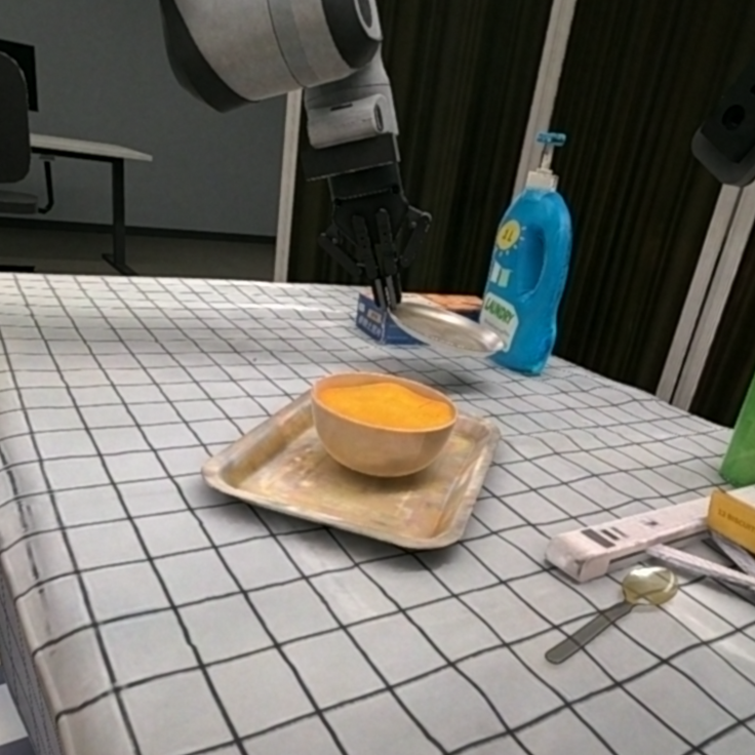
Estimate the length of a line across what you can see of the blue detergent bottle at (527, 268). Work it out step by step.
Physical size ~ 22.2 cm
Edges: (509, 370), (542, 190)
Apparent size = sqrt((542 - 509)**2 + (370 - 190)**2) = 183 px
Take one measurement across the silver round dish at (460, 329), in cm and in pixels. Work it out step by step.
Physical size ~ 13.7 cm
Edges: (388, 311), (501, 348)
Apparent size = sqrt((501 - 388)**2 + (348 - 311)**2) = 119 px
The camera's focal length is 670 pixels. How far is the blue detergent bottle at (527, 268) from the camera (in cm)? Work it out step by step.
Depth = focal length * physical size / apparent size = 670 * 22.2 / 183 = 81.3 cm
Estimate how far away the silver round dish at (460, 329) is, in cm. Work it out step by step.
Depth = focal length * physical size / apparent size = 670 * 13.7 / 119 = 77.1 cm
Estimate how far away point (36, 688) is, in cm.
34.1
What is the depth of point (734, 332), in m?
1.02
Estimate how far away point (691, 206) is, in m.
1.03
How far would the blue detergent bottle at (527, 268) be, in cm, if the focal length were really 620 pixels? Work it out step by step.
Depth = focal length * physical size / apparent size = 620 * 22.2 / 183 = 75.2 cm
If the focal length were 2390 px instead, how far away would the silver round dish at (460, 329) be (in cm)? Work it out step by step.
Depth = focal length * physical size / apparent size = 2390 * 13.7 / 119 = 275.2 cm
